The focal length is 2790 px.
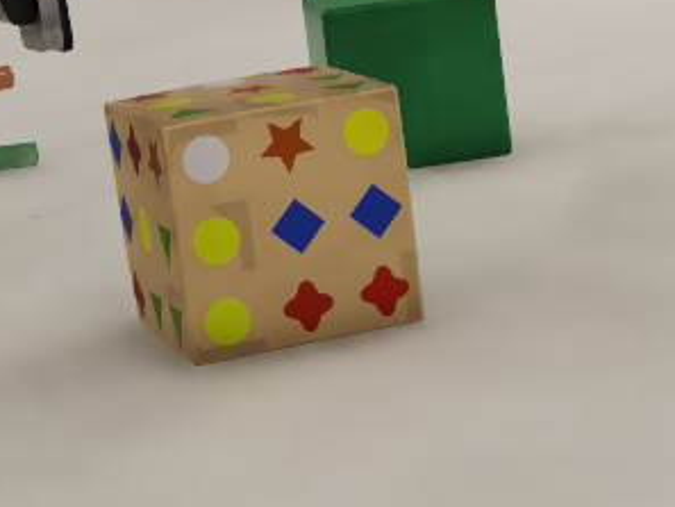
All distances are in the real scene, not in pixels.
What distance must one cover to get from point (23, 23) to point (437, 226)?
0.160 metres

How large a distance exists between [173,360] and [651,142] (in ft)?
0.756

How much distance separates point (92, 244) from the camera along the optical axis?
2.460 ft

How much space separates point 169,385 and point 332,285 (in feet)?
0.145

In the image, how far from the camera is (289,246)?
0.603 m

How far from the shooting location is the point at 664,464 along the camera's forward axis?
49.0 centimetres

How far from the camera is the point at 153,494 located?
0.511 meters

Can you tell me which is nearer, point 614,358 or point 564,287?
point 614,358

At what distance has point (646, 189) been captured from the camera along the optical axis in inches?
28.71

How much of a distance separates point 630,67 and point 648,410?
423mm

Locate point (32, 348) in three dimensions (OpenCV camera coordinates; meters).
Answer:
(-0.070, 0.022, 0.637)

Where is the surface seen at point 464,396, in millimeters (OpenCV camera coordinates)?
(25, 28, 551)

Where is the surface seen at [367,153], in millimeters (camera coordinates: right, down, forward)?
(6, -22, 604)

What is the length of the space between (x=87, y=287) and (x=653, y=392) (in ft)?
0.660

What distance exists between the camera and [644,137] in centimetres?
80.4

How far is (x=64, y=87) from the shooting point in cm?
106.1

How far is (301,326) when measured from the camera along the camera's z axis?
606mm

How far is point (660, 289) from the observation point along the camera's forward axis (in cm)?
61.8
